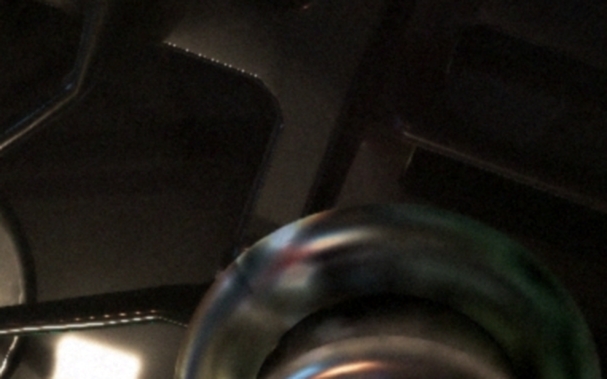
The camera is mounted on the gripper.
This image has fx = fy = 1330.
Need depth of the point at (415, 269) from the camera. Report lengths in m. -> Approx. 0.177 meters.
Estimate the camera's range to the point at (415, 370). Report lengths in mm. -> Approx. 157 millimeters.
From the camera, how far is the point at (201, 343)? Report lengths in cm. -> Approx. 18.5 centimeters.
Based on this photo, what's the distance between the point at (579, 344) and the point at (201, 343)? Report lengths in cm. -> Approx. 5.2 centimeters.
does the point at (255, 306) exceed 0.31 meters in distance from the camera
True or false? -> False.
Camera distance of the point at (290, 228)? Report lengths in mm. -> Approx. 181 millimeters.
